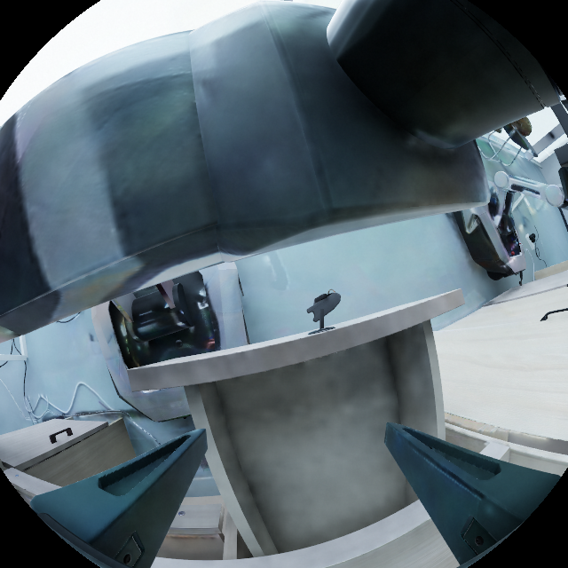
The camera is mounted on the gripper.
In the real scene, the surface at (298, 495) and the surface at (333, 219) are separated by 31.2 cm, point to point.
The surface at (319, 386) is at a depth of 24.1 cm.
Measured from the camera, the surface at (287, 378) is 23.9 cm away.
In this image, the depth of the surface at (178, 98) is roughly 7.1 cm.
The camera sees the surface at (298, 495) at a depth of 20.3 cm.
